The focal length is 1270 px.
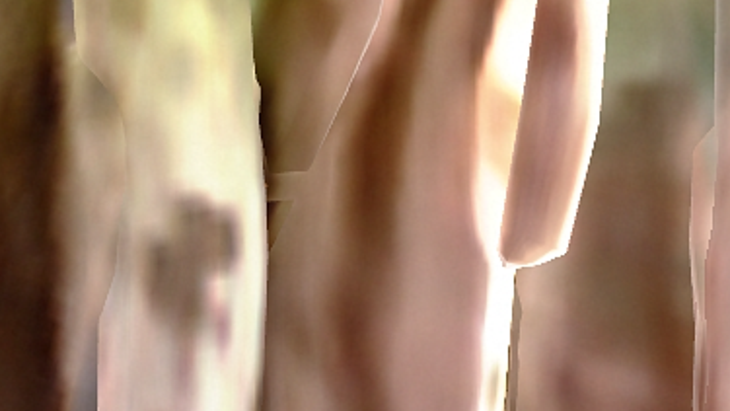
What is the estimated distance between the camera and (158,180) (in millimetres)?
144

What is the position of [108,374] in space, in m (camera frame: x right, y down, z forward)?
(-0.029, 0.019, 0.142)

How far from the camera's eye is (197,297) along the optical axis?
0.469 feet

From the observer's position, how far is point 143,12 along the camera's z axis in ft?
0.474

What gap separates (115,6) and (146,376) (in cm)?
4.2

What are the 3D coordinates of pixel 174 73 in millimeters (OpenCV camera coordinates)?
(-22, -15, 145)

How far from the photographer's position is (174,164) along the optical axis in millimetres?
145

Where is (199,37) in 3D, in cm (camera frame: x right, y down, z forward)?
(-1.9, -1.9, 14.6)

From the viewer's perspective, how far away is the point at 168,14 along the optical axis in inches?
5.72

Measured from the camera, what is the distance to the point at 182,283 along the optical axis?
0.143m

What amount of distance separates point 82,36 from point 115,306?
0.032 meters

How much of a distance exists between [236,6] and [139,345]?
0.141ft

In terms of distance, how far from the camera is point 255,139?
15.6 cm

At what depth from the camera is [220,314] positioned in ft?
0.476

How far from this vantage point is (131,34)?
0.144 m
